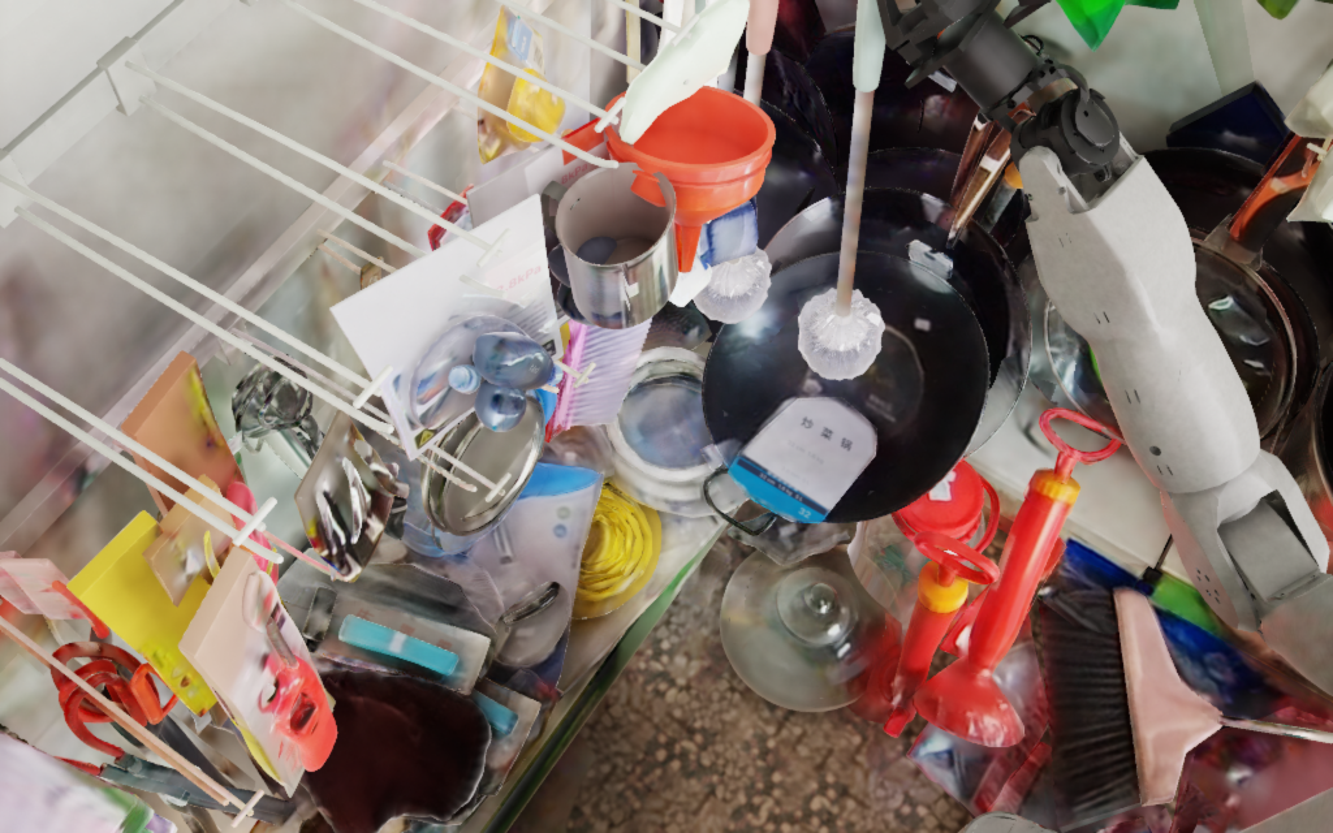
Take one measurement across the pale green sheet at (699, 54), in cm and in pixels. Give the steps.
Actual size ≈ 11.7 cm
Edge pixels: (619, 127), (748, 10)
Size in pixels = sqrt((748 - 619)^2 + (127 - 10)^2) = 174 px
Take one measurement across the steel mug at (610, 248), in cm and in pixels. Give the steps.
Actual size ≈ 7.4 cm
Edge pixels: (566, 261), (674, 230)
Size in pixels = sqrt((674 - 566)^2 + (261 - 230)^2) = 112 px
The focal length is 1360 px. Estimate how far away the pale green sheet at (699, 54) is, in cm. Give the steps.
Depth = focal length * actual size / size in pixels = 1360 * 11.7 / 174 = 91.4 cm
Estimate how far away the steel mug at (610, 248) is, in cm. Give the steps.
Depth = focal length * actual size / size in pixels = 1360 * 7.4 / 112 = 89.9 cm
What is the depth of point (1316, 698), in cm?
171.0
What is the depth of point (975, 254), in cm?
156.5
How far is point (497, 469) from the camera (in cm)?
138.2
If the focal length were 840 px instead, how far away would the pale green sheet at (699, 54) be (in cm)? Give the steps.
Depth = focal length * actual size / size in pixels = 840 * 11.7 / 174 = 56.5 cm
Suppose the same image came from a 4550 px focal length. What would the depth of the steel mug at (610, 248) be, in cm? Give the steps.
Depth = focal length * actual size / size in pixels = 4550 * 7.4 / 112 = 300.6 cm
